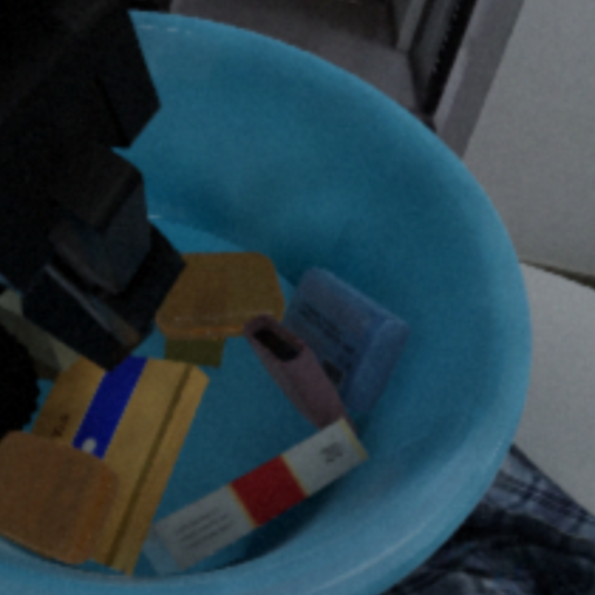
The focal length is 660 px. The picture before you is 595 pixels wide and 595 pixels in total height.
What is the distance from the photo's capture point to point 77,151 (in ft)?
0.423

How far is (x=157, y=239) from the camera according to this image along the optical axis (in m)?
0.181

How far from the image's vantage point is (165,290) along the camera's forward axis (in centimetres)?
19.2

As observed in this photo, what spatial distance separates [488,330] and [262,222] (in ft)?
0.592

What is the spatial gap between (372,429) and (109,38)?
230mm

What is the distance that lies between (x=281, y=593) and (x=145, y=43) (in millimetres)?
285

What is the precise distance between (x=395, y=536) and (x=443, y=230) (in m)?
0.160

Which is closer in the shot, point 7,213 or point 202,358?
point 7,213

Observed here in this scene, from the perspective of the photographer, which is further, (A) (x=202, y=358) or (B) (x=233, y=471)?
(A) (x=202, y=358)

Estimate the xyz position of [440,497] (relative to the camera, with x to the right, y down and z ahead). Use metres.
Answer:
(0.041, 0.061, 0.190)

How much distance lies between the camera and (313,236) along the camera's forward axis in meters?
0.373

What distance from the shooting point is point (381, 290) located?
0.336 meters

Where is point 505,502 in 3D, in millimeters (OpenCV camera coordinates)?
(97, 103, 303)

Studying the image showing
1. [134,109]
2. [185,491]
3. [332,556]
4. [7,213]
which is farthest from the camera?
[185,491]

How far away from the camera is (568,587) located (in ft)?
0.866

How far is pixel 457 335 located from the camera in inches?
10.45

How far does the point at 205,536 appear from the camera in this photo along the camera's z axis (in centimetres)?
23.2
